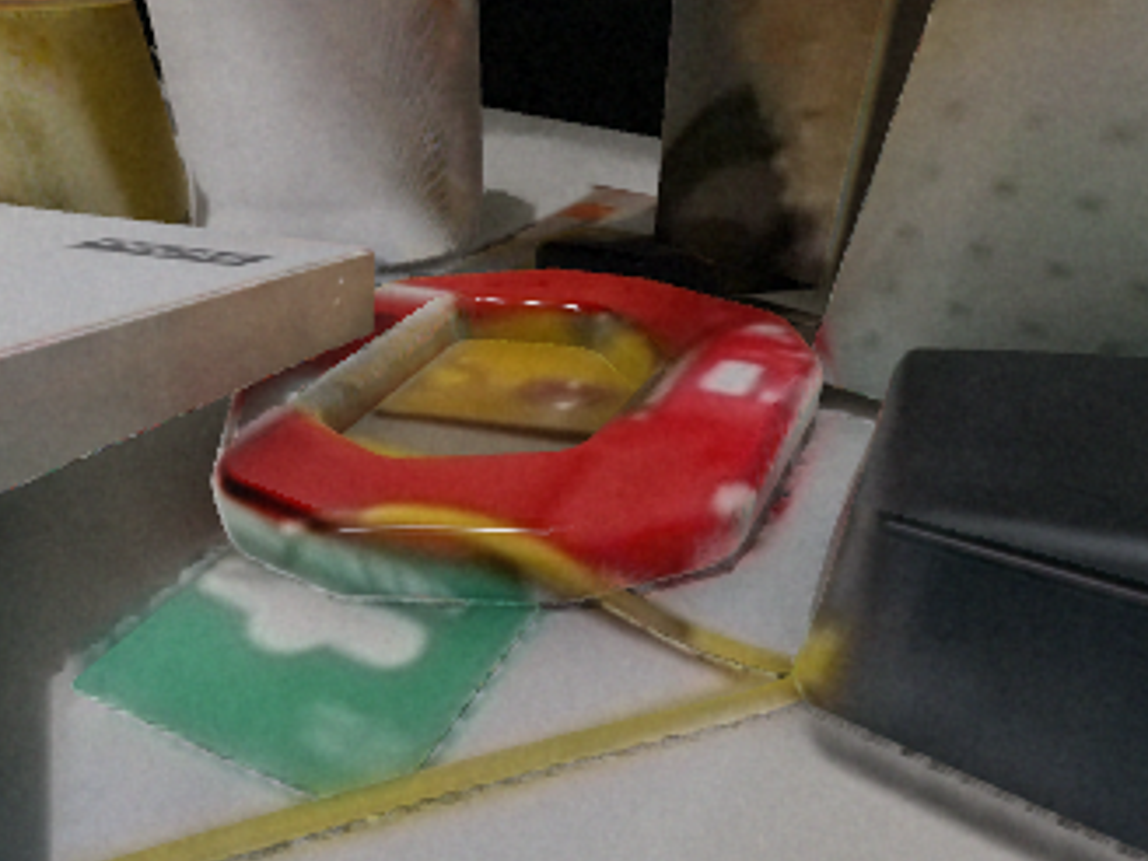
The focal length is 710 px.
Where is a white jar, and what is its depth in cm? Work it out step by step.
Location: (355, 110)
Endpoints: (164, 71), (478, 60)
Span in pixels = sqrt((478 - 164)^2 + (71 - 60)^2) = 314 px
Real span: about 5.4 cm
Depth = focal length * real span / span in pixels = 710 * 5.4 / 314 = 12.2 cm
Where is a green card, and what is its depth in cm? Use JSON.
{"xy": [232, 631], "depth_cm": 6.4}
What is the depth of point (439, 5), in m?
0.12
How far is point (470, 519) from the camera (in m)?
0.06
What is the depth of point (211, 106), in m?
0.12
